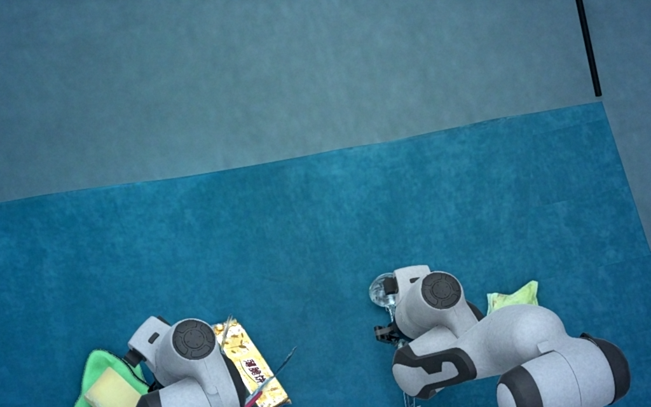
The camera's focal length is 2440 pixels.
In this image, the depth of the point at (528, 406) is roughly 3.8 m.
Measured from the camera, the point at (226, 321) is 4.4 m away.
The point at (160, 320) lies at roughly 4.0 m from the camera.
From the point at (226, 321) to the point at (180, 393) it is 0.6 m.
